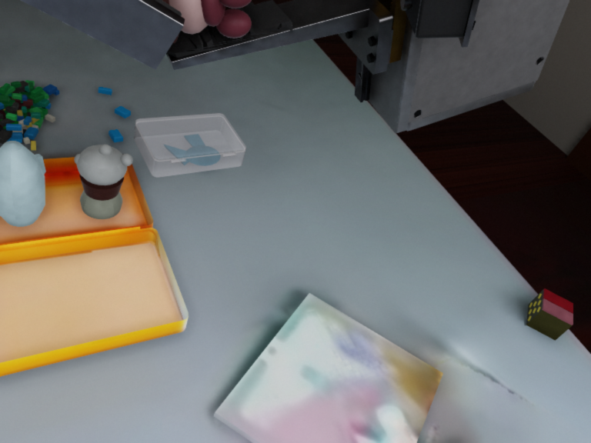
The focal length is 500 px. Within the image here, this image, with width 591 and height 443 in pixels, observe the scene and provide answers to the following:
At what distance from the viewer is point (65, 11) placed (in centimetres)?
14.9

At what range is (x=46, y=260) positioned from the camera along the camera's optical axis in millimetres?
383

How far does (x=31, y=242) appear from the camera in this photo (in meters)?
0.368

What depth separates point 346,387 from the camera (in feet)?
1.222

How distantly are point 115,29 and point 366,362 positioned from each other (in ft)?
1.023

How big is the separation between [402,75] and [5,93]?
42.6cm

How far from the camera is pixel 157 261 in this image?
0.410 metres

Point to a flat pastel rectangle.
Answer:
(358, 375)

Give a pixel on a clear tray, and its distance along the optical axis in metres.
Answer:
[165, 144], 0.476 metres

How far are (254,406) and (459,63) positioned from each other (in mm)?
250

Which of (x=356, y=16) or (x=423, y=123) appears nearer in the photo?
(x=356, y=16)

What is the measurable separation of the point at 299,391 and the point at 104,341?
0.455ft

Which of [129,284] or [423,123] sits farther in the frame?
[129,284]

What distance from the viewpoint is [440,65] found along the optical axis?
0.226 meters

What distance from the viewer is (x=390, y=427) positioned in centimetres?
36.0

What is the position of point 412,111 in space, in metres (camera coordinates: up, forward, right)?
(0.053, 0.241, 0.056)

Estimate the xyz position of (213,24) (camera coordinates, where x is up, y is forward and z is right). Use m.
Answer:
(0.069, 0.178, -0.029)

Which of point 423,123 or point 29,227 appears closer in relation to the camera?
point 423,123

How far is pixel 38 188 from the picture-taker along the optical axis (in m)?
0.375
